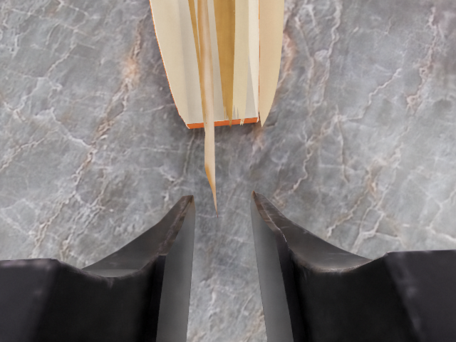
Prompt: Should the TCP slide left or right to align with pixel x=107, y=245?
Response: Left.

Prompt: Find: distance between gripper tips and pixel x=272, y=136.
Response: 9.4 cm.

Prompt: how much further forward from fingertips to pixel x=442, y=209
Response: 2.9 cm.

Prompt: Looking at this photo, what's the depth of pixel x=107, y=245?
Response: 21.5 cm.

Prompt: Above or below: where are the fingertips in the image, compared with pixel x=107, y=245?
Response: Above.

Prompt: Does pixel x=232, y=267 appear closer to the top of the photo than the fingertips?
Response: No.

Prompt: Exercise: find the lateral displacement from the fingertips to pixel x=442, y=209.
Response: Right: 15.0 cm.

